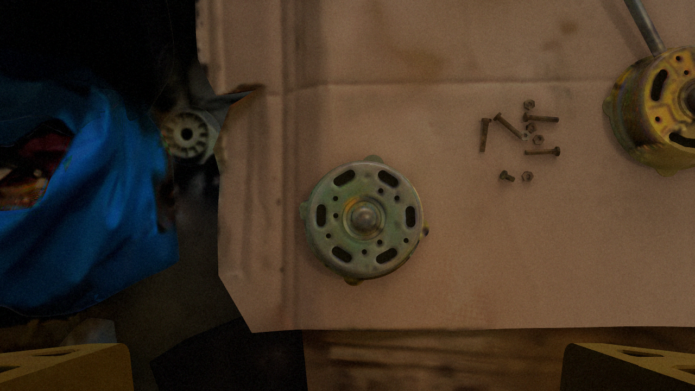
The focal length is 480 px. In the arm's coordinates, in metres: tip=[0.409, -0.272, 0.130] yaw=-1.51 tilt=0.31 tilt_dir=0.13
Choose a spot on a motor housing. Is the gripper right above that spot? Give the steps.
Motor housing: at (343, 221)
Going straight down, the gripper lands at: (354, 271)
Gap right in the picture: about -0.007 m
Gap up in the picture: about 0.031 m
Picture right, in the arm's axes = (cos(yaw), sin(yaw)) = (cos(-1.51), sin(-1.51)) = (0.061, -0.998)
Picture up, in the arm's axes = (-sin(yaw), cos(yaw)) = (0.998, 0.061)
Move = gap right * picture right + gap up * picture up = -0.007 * (0.061, -0.998) + 0.031 * (0.998, 0.061) = (0.031, 0.009) m
Target = tip + move = (0.409, -0.272) + (0.031, 0.009) = (0.440, -0.263) m
Length of the move = sqrt(0.031^2 + 0.009^2) = 0.032 m
Lined up (within 0.02 m)? 0.032 >= 0.02, so no
